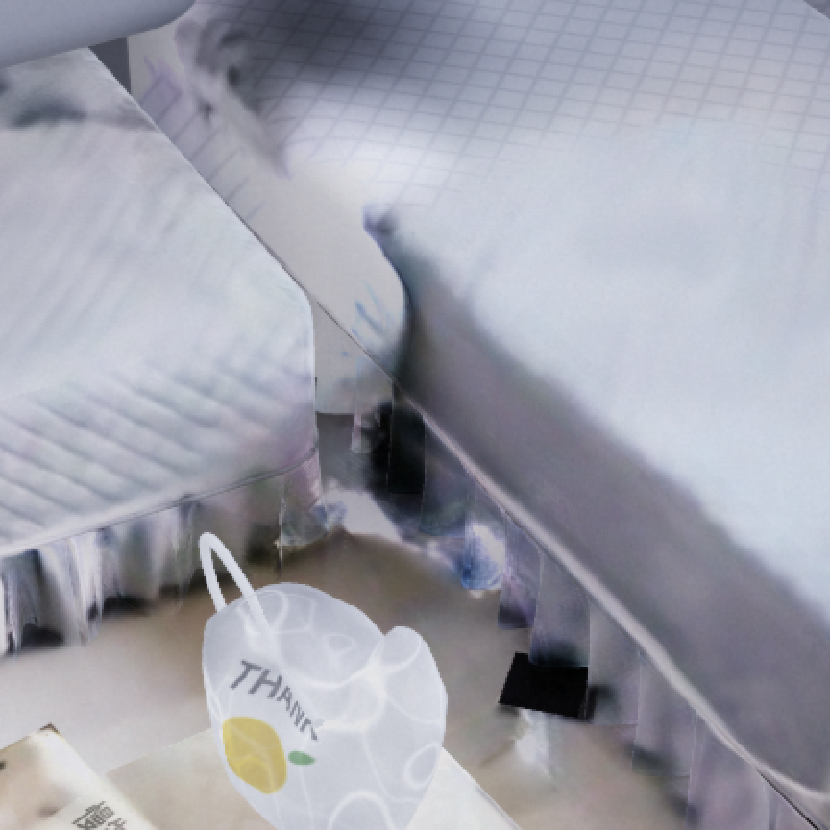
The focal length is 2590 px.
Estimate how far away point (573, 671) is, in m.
3.111
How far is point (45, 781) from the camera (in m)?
2.325
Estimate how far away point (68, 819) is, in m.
2.269
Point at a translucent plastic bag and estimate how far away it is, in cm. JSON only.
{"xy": [381, 700], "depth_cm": 224.4}
